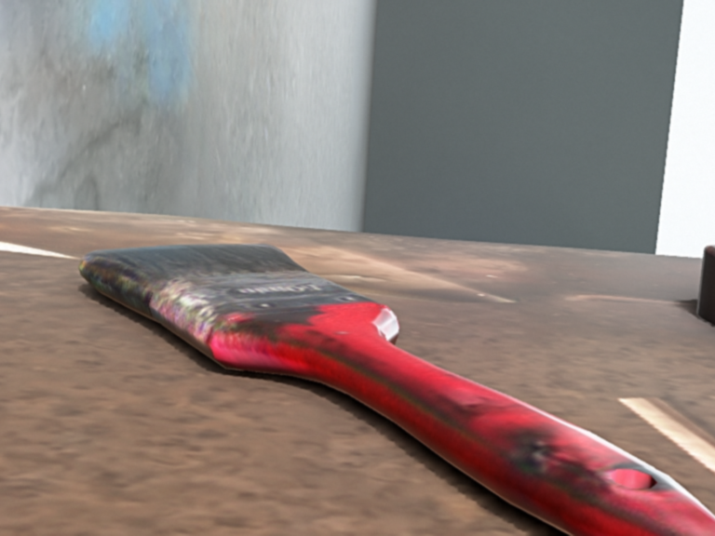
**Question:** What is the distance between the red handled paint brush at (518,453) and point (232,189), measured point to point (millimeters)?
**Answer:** 1097 mm

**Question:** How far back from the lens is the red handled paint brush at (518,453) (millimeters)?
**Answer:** 181 mm

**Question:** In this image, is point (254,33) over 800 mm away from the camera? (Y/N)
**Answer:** Y

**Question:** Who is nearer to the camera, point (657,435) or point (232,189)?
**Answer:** point (657,435)

